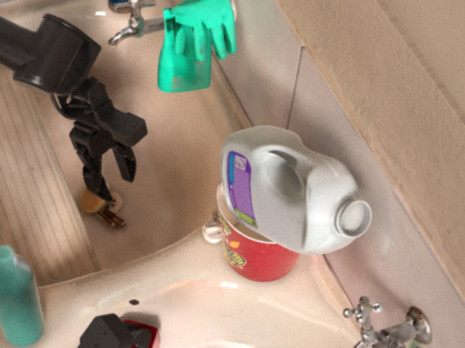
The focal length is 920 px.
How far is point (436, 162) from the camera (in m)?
1.061
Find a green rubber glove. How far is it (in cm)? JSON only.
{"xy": [220, 11], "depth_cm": 152.9}
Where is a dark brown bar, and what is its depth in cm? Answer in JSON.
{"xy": [105, 217], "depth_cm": 183.4}
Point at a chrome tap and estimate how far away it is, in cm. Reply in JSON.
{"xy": [413, 322], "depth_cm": 120.6}
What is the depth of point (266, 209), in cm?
129.0
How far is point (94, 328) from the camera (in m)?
1.061
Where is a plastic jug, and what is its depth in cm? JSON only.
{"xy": [312, 199], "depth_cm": 118.5}
